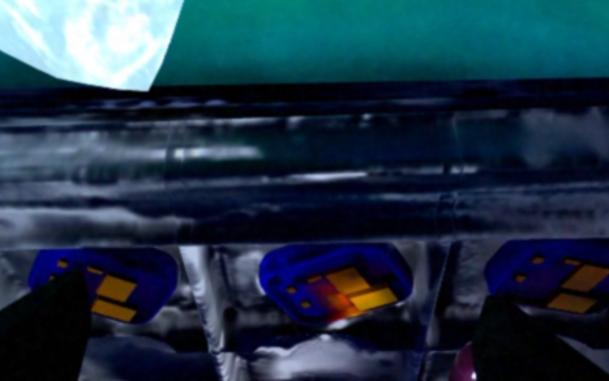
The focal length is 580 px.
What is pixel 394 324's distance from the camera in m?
0.193

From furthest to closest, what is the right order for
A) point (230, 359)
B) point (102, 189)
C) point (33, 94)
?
1. point (230, 359)
2. point (33, 94)
3. point (102, 189)

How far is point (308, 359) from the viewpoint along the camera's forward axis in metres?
0.223

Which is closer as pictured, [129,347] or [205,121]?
[205,121]

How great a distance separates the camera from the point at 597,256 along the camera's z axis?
0.162 metres

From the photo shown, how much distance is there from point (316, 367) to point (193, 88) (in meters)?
0.119

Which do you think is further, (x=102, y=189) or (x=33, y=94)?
(x=33, y=94)

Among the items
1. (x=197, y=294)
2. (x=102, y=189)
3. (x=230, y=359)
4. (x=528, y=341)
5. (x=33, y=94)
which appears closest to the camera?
(x=528, y=341)

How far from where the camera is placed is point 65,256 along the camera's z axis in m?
0.161

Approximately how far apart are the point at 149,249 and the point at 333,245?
5.4 centimetres

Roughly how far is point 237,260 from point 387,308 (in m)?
0.056

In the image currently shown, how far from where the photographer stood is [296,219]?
0.492ft

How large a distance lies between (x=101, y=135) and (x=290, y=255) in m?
0.061

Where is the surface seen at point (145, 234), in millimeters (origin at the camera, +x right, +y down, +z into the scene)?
(-42, 11, 149)

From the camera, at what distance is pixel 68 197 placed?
0.471 feet

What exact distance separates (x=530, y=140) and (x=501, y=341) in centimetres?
5.9

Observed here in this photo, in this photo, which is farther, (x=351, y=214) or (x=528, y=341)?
(x=351, y=214)

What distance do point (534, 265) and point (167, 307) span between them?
0.385 feet

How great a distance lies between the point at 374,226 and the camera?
148mm

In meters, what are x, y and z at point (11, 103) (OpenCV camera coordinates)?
(-0.093, -0.028, 0.179)

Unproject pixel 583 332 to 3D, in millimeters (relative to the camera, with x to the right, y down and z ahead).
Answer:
(90, 46, 190)

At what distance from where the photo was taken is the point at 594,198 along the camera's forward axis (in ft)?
0.476

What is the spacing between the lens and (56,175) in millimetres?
139
